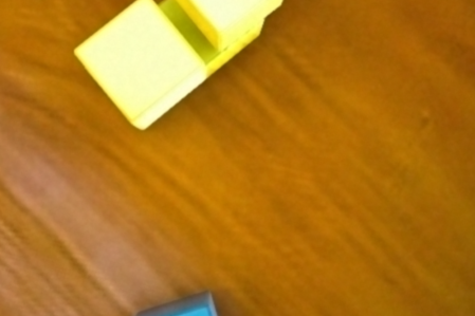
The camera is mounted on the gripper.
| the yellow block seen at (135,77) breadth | 1 inch |
